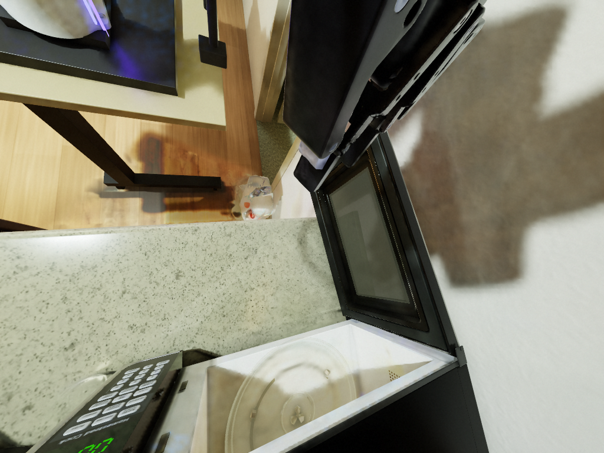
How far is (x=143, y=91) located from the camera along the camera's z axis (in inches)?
18.62

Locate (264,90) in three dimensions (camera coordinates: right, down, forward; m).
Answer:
(-0.277, -1.006, 1.339)

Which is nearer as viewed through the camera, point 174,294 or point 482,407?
point 482,407

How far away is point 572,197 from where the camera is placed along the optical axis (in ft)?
0.61

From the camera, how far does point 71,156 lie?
106.5 cm

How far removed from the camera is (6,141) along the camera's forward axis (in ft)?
3.20

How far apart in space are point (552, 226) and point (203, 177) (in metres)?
1.42

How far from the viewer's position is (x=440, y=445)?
0.21 m

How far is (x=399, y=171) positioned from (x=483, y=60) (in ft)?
0.54

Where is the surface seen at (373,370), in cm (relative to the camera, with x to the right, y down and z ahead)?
(15.1, 30.4, 38.2)

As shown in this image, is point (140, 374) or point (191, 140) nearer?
point (140, 374)

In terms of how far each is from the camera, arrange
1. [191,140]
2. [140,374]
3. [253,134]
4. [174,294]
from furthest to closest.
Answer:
[253,134]
[191,140]
[174,294]
[140,374]

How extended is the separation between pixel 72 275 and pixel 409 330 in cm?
60.0

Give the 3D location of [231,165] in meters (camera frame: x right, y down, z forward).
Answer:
(-0.553, -0.479, 1.421)

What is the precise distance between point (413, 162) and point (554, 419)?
0.37m

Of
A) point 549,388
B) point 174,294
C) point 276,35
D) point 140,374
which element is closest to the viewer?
point 549,388

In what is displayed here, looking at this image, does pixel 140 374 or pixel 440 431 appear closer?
pixel 440 431

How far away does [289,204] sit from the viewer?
0.94m

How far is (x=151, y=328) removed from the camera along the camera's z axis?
0.35 meters

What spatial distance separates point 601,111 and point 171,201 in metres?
1.55

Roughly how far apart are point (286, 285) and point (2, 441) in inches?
18.50

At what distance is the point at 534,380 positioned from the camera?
21.6cm

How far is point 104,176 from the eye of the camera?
101.5 cm
